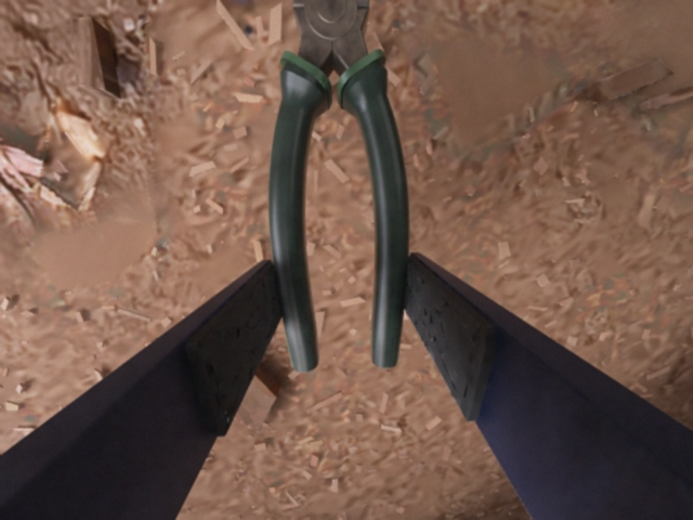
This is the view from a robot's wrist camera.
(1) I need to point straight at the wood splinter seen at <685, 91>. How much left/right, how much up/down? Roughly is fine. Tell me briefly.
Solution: You'd go 0.24 m right and 0.11 m up.
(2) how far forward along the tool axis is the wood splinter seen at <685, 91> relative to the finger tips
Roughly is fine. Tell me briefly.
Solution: About 0.08 m.
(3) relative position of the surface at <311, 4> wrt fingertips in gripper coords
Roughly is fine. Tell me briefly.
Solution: Should be 0.01 m left, 0.10 m up and 0.01 m forward.
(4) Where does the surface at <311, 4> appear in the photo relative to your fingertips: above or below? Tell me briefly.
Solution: The surface at <311, 4> appears above the fingertips in the photo.
